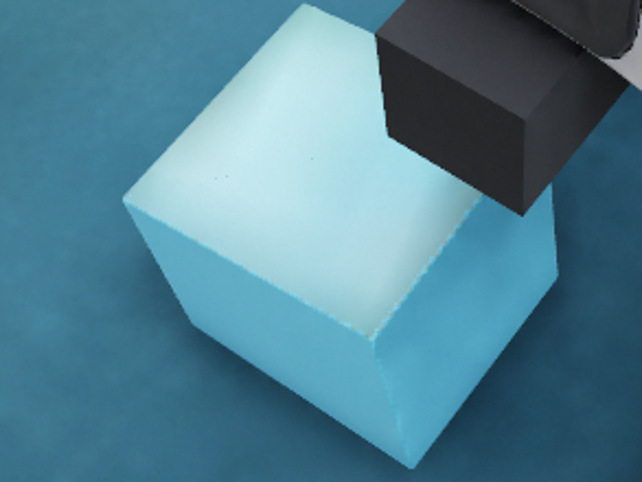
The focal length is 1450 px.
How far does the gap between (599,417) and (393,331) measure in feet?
0.270

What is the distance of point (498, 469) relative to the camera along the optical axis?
362 mm

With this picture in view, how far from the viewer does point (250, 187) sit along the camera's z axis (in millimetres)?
329

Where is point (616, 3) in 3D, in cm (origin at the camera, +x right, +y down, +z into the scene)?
(3.6, -2.9, 17.4)

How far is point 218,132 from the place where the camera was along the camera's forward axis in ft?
1.110

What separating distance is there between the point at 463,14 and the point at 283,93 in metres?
0.145

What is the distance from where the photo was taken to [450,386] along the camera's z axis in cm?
35.7

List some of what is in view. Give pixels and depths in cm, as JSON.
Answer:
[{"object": "light blue cube", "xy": [395, 250], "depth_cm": 31.5}]

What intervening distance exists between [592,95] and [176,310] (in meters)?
0.206

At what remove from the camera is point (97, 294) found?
1.310 feet

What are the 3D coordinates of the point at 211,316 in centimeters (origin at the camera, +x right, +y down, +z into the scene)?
(-2.7, 1.9, 36.9)

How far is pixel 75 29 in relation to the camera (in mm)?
447

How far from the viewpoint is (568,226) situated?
395 mm

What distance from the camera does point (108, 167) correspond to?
420 mm

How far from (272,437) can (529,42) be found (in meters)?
0.197
